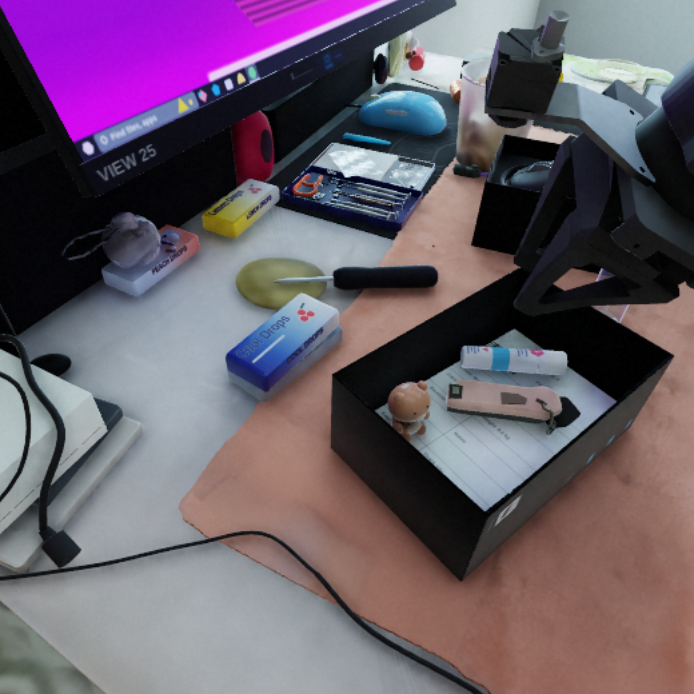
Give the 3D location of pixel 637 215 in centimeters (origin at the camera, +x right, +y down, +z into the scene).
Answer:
(11.6, -5.3, 22.7)

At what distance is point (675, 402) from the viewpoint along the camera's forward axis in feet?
1.344

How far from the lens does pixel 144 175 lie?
1.609ft

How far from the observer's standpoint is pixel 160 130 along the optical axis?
14.32 inches

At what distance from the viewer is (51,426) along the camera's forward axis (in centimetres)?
31.3

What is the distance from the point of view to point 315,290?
48.2 cm

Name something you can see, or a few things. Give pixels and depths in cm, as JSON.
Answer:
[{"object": "light blue mouse", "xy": [418, 106], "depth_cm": 71.2}, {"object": "blue screwdriver case", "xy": [316, 172], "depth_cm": 64.2}]

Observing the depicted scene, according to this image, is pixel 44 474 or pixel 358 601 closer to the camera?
pixel 358 601

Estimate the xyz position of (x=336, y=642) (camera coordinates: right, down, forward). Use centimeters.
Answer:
(-0.5, 15.2, 28.5)

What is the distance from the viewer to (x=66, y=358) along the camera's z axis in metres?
0.405

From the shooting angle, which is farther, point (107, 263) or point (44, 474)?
point (107, 263)

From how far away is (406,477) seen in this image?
304 mm

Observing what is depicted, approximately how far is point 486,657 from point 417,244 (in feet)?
1.208

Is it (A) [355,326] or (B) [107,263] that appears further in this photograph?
(B) [107,263]

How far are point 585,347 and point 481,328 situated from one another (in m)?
0.072

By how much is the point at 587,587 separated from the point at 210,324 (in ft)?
1.060

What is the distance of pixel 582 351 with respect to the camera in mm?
393

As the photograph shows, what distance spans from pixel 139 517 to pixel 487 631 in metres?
0.206
